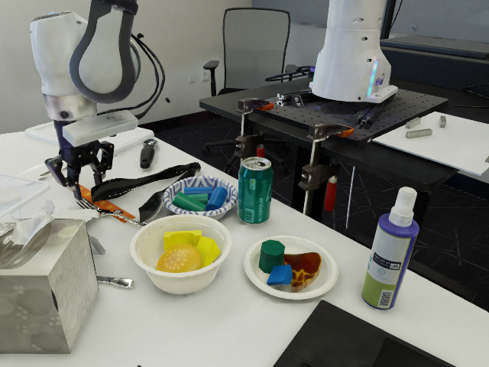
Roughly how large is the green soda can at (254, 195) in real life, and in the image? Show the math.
True span ≈ 12.9 cm
Edge pixels: (254, 224), (256, 156)
Apparent span = √((256 - 254)² + (224 - 156)²) = 68 px
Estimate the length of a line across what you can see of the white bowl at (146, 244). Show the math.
True span ≈ 14.3 cm
Edge pixels: (150, 278), (215, 219)
Apparent span = √((215 - 150)² + (278 - 219)²) = 88 px
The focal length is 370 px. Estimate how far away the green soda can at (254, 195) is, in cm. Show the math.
Depth = focal length × true span / apparent span = 370 × 12.9 / 68 = 70.2 cm
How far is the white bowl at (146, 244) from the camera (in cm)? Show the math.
Depth = focal length × true span / apparent span = 370 × 14.3 / 88 = 60.1 cm
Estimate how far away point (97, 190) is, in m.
0.753
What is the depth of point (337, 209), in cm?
219.1
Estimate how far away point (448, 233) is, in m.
2.006
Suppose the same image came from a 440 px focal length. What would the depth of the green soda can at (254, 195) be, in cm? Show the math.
Depth = focal length × true span / apparent span = 440 × 12.9 / 68 = 83.5 cm
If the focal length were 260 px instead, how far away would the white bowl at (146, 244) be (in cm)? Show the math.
Depth = focal length × true span / apparent span = 260 × 14.3 / 88 = 42.2 cm
